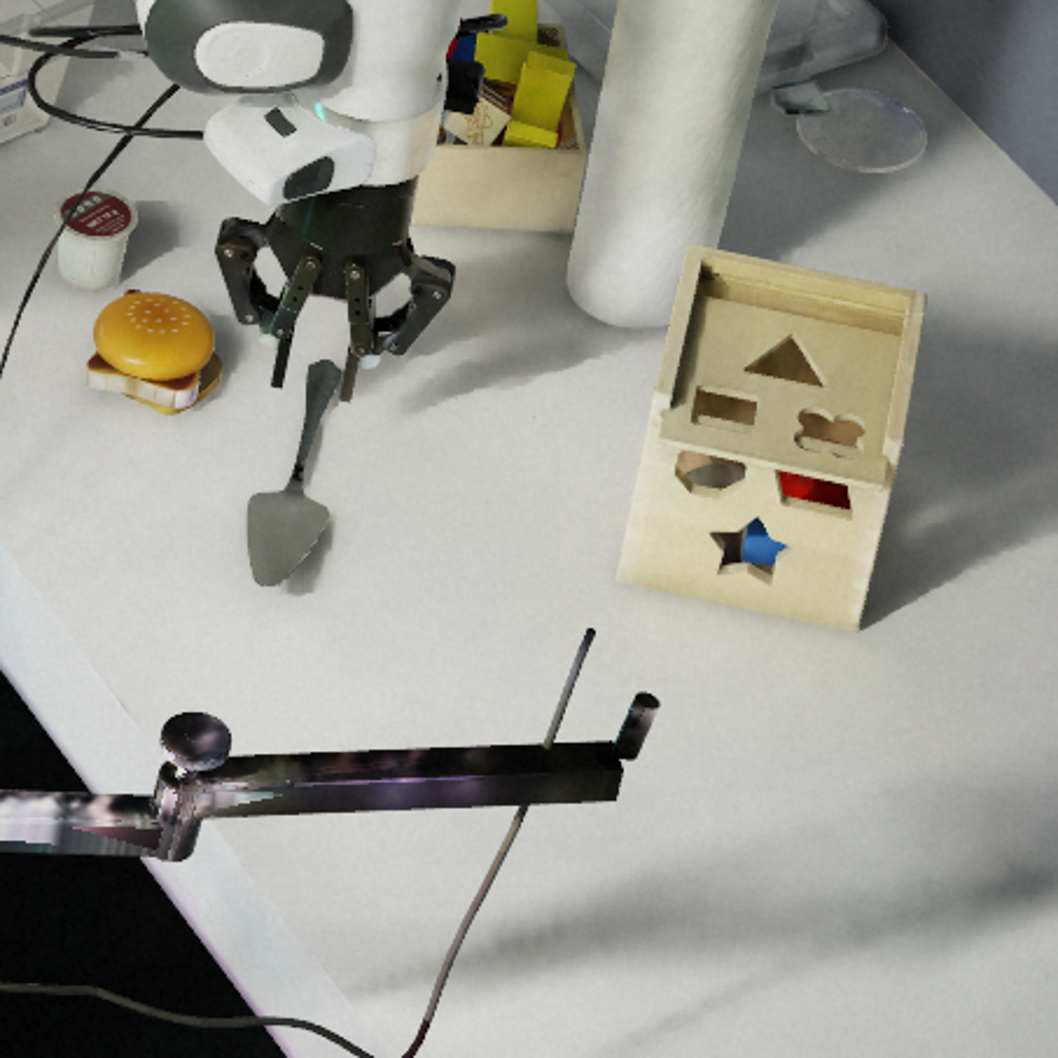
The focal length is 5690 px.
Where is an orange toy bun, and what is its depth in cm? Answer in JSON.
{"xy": [178, 325], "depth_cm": 330.7}
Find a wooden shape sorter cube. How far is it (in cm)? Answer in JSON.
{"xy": [741, 332], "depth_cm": 321.7}
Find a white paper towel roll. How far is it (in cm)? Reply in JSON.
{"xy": [620, 265], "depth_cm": 338.6}
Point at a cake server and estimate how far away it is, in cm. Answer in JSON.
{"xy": [274, 543], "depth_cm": 320.8}
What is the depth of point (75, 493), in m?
3.243
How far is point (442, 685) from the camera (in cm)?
315.6
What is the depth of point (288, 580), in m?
3.208
